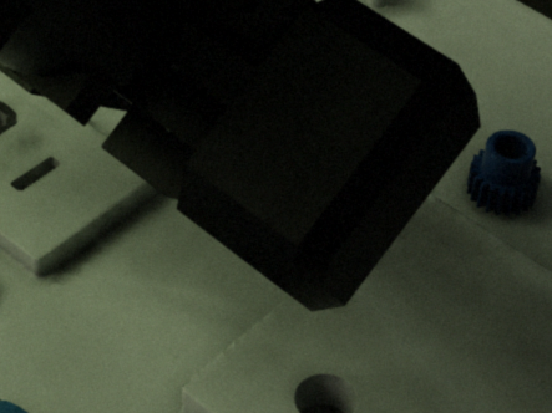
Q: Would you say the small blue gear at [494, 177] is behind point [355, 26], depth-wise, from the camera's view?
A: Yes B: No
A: A
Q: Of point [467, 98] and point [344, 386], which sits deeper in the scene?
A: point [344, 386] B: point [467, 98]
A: A
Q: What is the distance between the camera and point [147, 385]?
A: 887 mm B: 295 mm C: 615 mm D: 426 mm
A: D
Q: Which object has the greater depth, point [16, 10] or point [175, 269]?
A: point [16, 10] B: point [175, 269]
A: B
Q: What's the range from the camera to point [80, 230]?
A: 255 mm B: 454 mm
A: B
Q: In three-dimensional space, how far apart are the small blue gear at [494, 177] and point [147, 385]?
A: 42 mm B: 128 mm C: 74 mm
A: B
